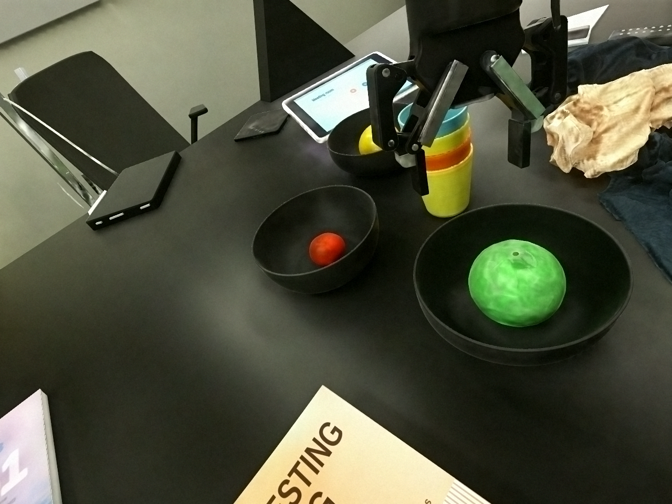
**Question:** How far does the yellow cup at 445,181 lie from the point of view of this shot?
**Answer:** 17.0 inches

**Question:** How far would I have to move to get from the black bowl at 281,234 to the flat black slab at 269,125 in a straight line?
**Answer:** 20.2 inches

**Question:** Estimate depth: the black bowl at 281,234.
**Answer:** 20.5 inches

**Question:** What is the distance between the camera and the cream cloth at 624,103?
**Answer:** 16.3 inches

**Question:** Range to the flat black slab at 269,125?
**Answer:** 36.5 inches

